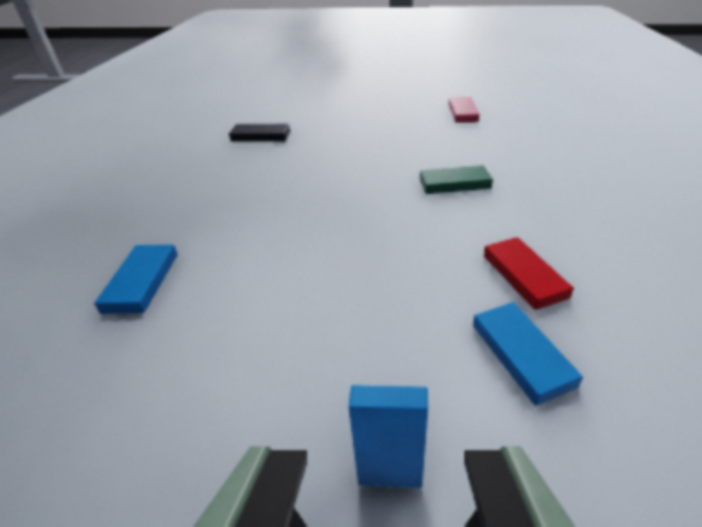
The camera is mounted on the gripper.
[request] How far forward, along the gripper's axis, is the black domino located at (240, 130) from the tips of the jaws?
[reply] 27.6 cm
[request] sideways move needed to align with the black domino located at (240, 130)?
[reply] Left: 11.7 cm
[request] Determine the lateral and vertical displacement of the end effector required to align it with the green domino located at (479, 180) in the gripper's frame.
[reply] Right: 5.8 cm and up: 7.0 cm
